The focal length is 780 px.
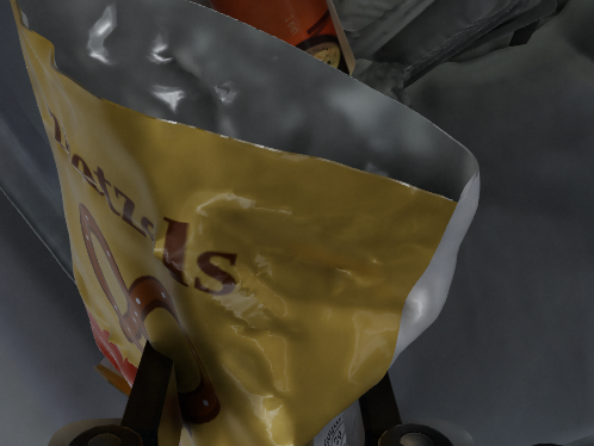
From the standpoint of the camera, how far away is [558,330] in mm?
416

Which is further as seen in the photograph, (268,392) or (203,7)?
(203,7)

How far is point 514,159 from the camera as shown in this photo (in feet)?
1.95

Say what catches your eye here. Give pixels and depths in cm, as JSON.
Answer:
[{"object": "yellow wrapper", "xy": [334, 215], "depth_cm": 11.8}]

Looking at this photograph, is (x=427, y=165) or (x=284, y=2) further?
(x=284, y=2)

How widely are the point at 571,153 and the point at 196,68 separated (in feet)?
1.50

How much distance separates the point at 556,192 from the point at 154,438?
44.9 cm

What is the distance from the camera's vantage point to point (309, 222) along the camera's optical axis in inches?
4.66

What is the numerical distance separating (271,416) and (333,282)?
26 mm

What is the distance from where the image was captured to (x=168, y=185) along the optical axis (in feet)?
0.39

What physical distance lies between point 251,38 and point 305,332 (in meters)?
0.06

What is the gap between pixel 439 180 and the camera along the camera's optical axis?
13.3 centimetres

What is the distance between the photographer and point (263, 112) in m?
0.15

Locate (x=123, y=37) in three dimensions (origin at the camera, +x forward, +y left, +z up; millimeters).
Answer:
(167, 38, 40)

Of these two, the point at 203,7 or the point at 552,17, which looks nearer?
the point at 203,7

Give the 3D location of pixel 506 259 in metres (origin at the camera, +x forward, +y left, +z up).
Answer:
(0.495, -0.132, -0.023)

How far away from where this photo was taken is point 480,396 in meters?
0.41

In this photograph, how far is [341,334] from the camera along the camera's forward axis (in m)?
0.13
